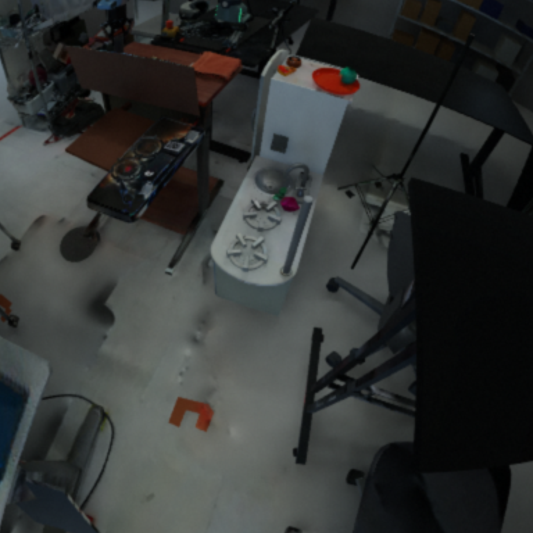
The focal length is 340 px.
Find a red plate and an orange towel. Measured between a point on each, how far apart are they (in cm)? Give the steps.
Red plate: at (321, 78), depth ≈ 121.3 cm
Orange towel: at (204, 65), depth ≈ 124.4 cm
Offset in the image plane ≈ 47.4 cm
Depth offset = 124.4 - 121.3 = 3.1 cm
Total distance = sqrt(offset in the image plane^2 + depth offset^2) = sqrt(47.4^2 + 3.1^2) = 47.5 cm
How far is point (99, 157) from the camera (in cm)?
104.3
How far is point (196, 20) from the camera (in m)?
1.600
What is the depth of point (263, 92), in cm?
120.9
